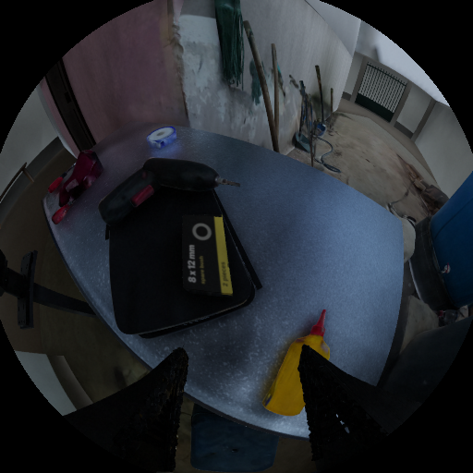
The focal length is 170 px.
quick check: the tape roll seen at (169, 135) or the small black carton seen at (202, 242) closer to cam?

the small black carton

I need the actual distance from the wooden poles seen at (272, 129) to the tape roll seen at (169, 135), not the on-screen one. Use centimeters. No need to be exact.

about 39 centimeters

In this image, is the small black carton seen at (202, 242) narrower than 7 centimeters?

yes

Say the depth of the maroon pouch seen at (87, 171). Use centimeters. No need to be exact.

about 32 centimeters

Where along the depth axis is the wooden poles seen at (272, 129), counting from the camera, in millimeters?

about 565 millimeters

